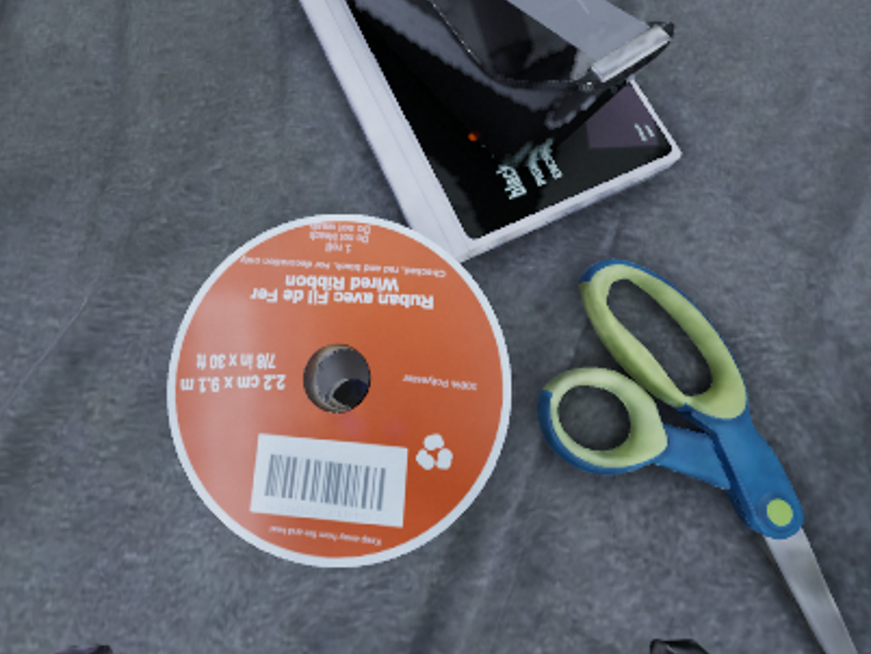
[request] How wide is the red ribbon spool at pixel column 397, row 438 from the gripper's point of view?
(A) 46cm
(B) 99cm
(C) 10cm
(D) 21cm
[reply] (C) 10cm
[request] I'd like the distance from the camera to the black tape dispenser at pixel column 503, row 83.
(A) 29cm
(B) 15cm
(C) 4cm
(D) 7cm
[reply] (B) 15cm
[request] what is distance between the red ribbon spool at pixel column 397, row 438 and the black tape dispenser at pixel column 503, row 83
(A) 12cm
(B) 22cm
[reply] (A) 12cm
